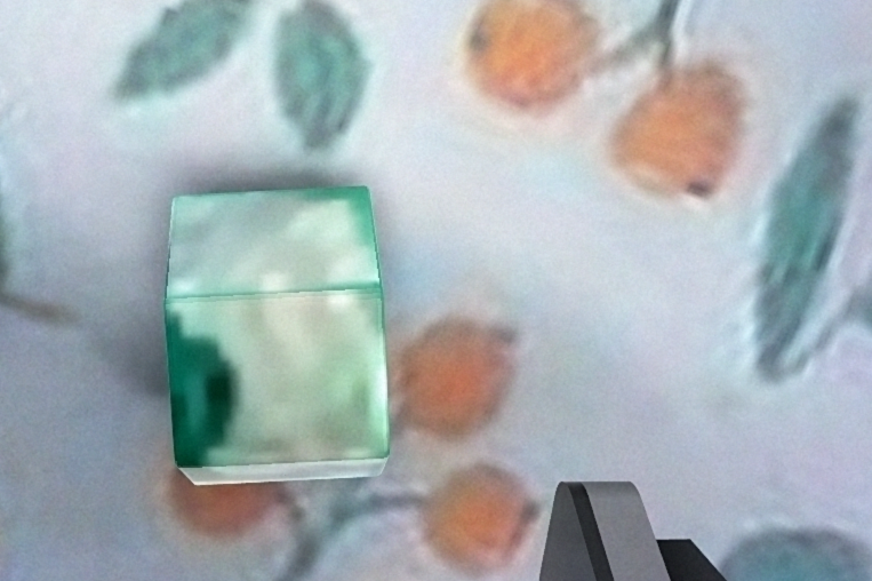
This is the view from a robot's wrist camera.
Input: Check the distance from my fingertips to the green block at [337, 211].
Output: Around 0.063 metres, I'd say.
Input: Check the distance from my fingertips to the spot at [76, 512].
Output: Around 0.098 metres, I'd say.
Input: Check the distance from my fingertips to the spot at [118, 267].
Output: Around 0.089 metres, I'd say.
